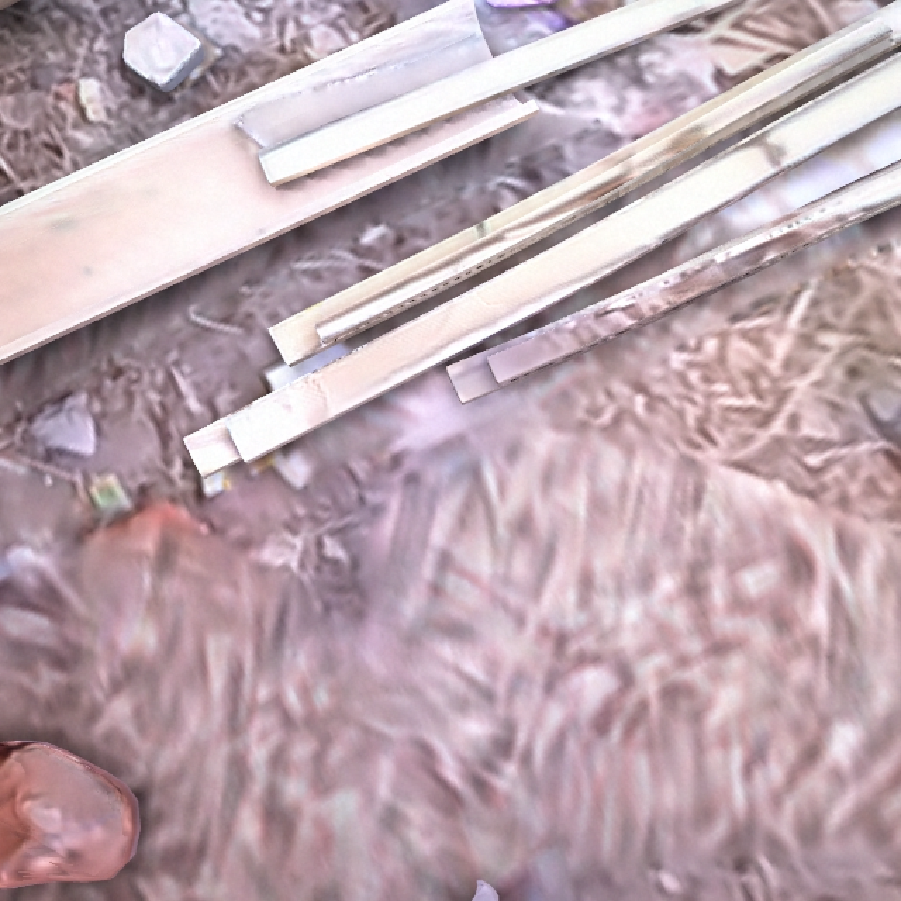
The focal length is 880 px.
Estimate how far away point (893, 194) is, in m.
0.420
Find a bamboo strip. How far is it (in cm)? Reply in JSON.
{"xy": [887, 193], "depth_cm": 42.0}
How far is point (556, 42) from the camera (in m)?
0.452
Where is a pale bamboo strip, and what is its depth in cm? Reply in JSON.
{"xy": [524, 69], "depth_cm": 45.0}
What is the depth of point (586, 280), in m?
0.424
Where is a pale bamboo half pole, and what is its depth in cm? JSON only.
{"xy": [197, 182], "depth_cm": 44.9}
